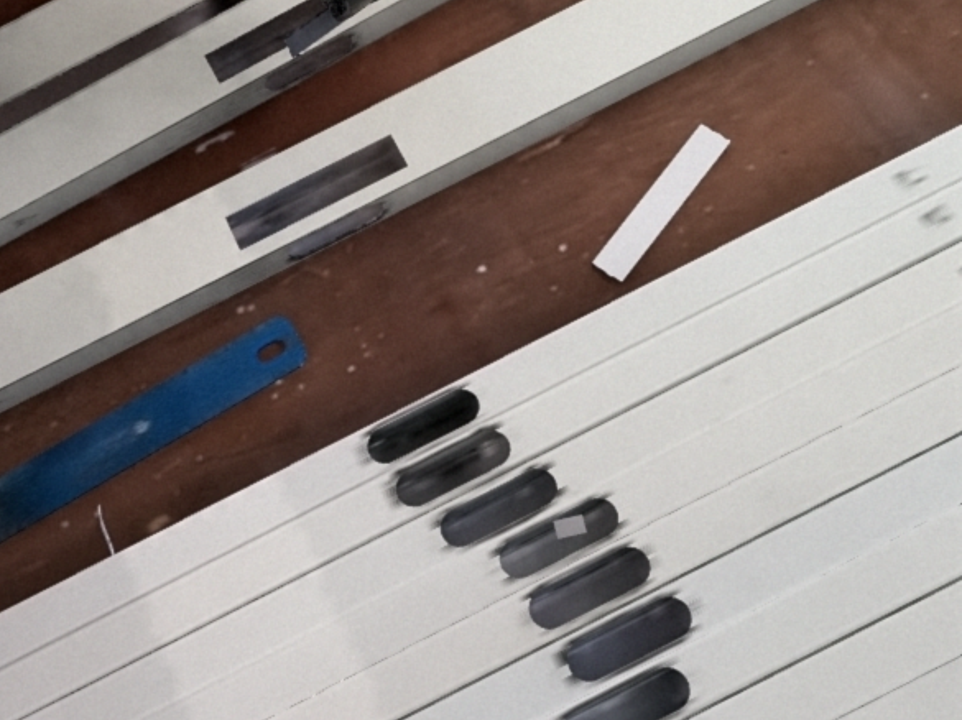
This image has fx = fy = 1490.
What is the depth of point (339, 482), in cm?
53.3
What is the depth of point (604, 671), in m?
0.509
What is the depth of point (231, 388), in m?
0.601
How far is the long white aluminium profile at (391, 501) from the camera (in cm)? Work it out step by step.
Real size ≈ 2.0 cm
Endpoints: (378, 476), (403, 525)
Apparent size = sqrt((403 - 378)^2 + (525 - 476)^2) = 55 px
Distance = focal length * real size / apparent size = 1490 * 2.0 / 55 = 54.2 cm
